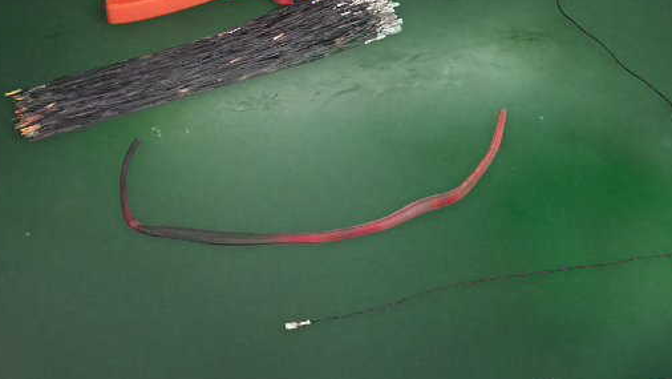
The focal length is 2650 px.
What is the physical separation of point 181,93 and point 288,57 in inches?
3.60

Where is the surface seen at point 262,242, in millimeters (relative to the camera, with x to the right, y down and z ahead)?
(-53, 38, 1915)

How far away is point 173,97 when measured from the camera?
203.5cm

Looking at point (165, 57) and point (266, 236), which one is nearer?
point (266, 236)

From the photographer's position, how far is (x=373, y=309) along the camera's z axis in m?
1.86

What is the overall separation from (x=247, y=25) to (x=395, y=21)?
11.7 cm

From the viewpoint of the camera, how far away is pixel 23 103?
203.4 cm

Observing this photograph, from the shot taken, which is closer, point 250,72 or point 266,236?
point 266,236

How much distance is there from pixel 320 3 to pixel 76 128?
233 mm

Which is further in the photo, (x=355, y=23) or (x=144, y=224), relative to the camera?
(x=355, y=23)

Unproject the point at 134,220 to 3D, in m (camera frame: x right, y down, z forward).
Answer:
(-0.147, 0.022, 1.934)

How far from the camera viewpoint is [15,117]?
6.639 ft

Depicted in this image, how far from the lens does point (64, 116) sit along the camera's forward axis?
2016 mm

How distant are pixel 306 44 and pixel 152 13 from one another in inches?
5.09

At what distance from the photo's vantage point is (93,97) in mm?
2028

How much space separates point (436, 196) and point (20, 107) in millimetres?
332

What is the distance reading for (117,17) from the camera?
6.897 feet

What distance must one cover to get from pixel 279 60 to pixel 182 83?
0.08 m

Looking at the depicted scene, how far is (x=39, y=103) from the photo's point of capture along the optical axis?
2029 millimetres

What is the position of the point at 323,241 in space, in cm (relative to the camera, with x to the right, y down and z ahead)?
(-0.9, 3.7, 191.7)

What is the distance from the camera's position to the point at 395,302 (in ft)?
6.12
